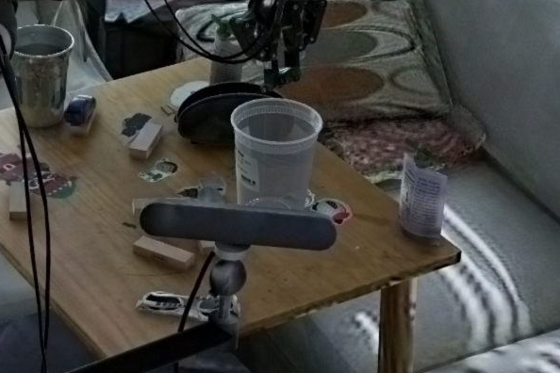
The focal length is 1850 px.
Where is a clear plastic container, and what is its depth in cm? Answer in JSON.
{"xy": [288, 141], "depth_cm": 230.8}
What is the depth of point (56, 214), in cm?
241.7
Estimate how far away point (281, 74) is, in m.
2.30
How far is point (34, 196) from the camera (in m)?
2.46
